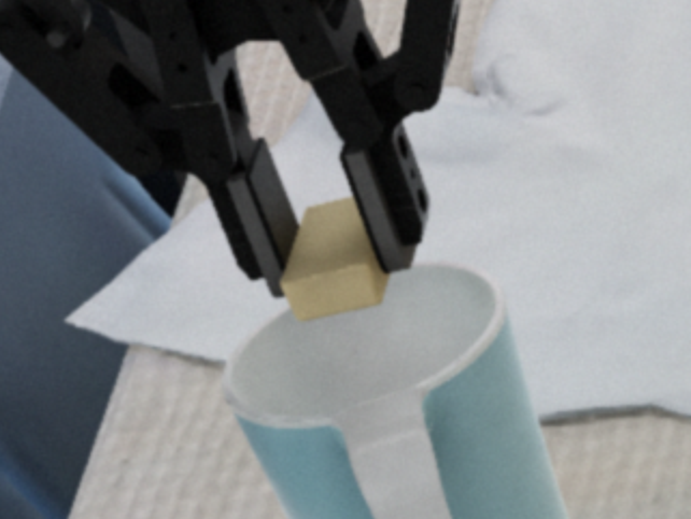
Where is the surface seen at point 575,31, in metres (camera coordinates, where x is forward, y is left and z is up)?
(1.944, -0.075, 0.075)

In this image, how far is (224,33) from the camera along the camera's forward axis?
1504 mm

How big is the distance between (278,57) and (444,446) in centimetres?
49.5

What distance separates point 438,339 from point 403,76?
11.7 centimetres

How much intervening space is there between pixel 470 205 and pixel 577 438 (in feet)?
0.56

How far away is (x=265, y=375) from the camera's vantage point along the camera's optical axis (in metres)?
1.59

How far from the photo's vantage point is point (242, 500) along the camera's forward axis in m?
1.74

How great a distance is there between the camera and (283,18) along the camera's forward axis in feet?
4.90

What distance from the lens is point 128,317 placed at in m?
1.87

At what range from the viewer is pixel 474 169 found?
1.87 m

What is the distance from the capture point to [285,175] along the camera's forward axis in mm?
1910

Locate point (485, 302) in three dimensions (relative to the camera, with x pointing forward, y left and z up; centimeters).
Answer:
(157.3, -3.7, -1.1)

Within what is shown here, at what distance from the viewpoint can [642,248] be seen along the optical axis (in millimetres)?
1789
